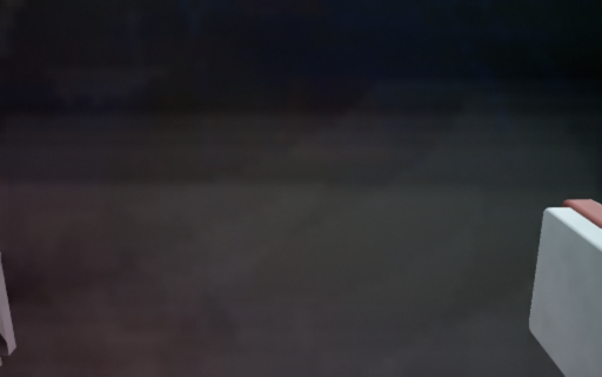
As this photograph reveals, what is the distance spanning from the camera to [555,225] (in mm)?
70

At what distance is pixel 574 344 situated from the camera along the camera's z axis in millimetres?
66

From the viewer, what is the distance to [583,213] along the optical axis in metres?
0.07

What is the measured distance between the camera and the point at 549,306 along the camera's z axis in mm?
72

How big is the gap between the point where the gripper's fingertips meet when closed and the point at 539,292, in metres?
0.04

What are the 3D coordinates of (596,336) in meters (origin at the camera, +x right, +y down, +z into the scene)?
(0.032, 0.016, 0.061)

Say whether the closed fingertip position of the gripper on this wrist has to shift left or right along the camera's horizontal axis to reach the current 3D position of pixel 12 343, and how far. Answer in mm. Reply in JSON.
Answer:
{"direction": "left", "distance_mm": 35}

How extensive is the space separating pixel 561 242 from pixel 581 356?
1.3cm

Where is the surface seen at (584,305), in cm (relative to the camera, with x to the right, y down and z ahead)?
(3.2, 1.3, 6.3)

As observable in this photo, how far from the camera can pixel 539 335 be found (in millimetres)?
75

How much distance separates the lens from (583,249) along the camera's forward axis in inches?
2.50

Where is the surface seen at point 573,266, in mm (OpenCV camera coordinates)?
(32, 9, 66)

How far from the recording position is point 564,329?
68 millimetres

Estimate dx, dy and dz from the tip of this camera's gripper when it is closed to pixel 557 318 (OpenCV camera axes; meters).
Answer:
(0.035, 0.005, -0.005)

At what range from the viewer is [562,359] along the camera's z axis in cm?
6.9

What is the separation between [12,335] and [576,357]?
0.233 ft

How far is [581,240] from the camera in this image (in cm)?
6.4
